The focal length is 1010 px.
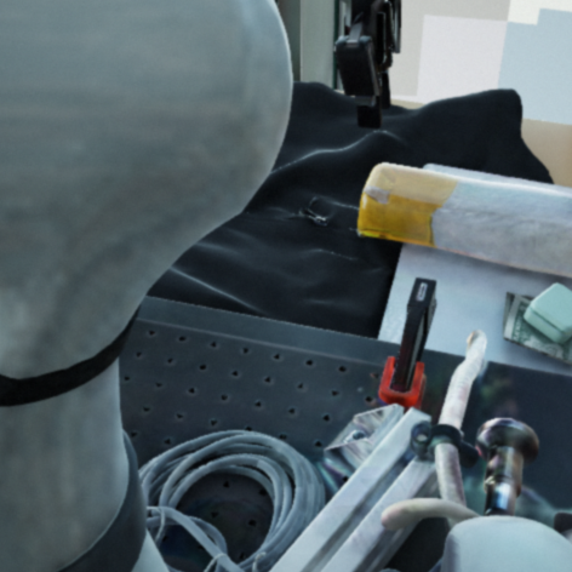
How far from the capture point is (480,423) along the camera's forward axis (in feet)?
2.375

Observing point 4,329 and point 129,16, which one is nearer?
point 129,16

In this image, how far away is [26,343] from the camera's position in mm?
321

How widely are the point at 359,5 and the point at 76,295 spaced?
592 mm

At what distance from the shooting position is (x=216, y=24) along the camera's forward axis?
0.283 meters

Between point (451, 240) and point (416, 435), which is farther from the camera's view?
point (451, 240)

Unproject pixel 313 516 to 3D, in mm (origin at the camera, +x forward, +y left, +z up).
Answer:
(635, -17, -146)

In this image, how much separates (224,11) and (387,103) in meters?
0.684

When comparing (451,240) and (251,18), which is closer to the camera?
(251,18)

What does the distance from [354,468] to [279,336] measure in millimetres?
161

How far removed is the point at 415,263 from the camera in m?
0.957

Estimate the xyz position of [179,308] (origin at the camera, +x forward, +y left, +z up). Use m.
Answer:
(0.823, 0.087, -0.018)

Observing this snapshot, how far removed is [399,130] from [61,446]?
2.653ft

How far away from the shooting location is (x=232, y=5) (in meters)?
0.287

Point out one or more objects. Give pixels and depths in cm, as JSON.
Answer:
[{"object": "long wrapped roll", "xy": [413, 213], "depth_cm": 94.3}, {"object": "banknotes", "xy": [564, 352], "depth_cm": 85.8}, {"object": "small mint-green block", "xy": [562, 307], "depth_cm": 87.1}]

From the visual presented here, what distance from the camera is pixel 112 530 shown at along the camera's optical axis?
42.6 centimetres

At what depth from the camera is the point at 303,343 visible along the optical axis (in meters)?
0.790

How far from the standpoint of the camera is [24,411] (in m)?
0.345
